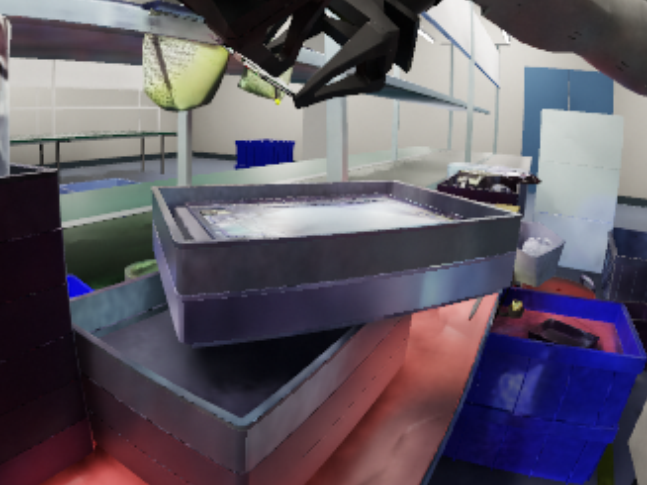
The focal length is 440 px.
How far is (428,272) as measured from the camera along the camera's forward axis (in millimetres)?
349

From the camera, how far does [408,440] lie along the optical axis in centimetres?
37.5

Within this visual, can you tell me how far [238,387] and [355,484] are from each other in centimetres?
12.6

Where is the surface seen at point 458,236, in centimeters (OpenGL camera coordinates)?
(11.2, 0.3, -35.4)

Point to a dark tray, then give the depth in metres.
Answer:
(370, 254), 0.319 metres

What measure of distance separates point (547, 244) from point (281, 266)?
30.55 inches

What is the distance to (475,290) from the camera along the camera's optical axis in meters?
0.383

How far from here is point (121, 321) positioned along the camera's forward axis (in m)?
0.378

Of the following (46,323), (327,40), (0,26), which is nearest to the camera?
(0,26)

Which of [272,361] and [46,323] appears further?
[272,361]

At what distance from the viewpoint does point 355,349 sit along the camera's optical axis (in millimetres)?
337

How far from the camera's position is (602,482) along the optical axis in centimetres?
110.1

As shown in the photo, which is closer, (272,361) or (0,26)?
(0,26)

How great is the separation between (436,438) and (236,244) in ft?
0.873

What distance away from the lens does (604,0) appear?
31.9cm

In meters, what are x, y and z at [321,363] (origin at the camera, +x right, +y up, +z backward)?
(0.000, -0.080, -0.285)

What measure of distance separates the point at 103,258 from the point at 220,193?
1.478ft

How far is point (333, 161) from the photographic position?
1.059 metres
